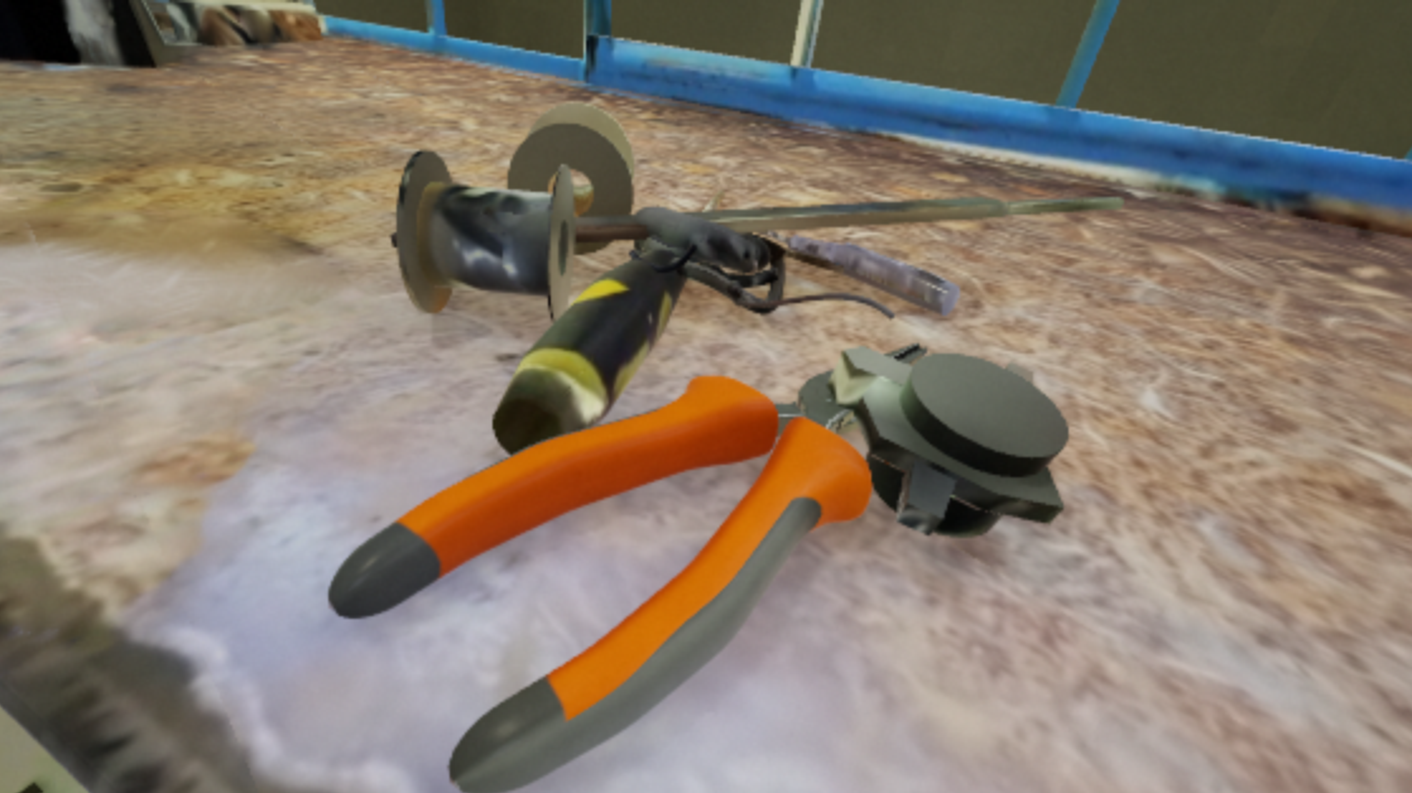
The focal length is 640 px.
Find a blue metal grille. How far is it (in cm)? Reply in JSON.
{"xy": [1019, 132], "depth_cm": 49.5}
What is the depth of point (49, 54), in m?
0.522
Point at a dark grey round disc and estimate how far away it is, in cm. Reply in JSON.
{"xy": [925, 463], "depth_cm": 13.9}
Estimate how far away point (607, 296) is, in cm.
18.4
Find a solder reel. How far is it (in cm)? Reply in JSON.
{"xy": [526, 256], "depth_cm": 20.1}
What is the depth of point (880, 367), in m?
0.161
